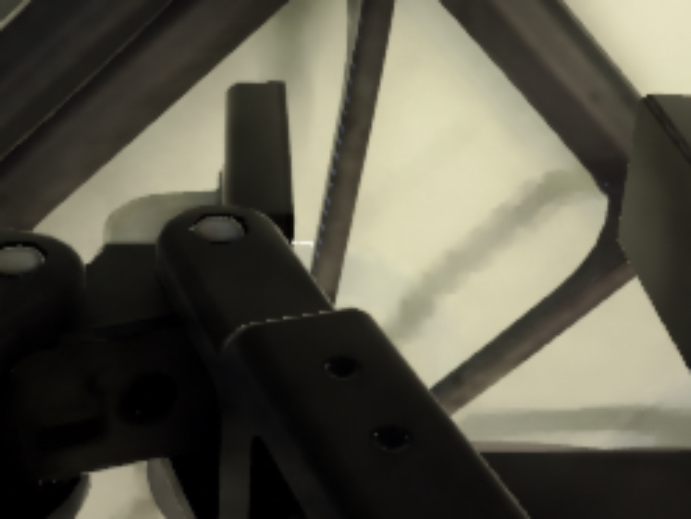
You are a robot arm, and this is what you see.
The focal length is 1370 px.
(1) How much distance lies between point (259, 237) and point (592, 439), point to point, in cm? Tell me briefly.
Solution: approx 29.9 cm
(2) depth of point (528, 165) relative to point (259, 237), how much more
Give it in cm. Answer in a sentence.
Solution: It's 23.4 cm farther away.
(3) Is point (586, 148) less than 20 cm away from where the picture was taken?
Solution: no
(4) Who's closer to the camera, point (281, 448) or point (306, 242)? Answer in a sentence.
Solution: That's point (281, 448).
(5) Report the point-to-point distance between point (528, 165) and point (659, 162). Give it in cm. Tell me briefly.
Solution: Best guess: 19.6 cm.
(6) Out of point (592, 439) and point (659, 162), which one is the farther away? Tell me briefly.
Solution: Point (592, 439).
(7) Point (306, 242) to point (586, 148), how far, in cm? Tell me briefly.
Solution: Straight line: 8.0 cm.
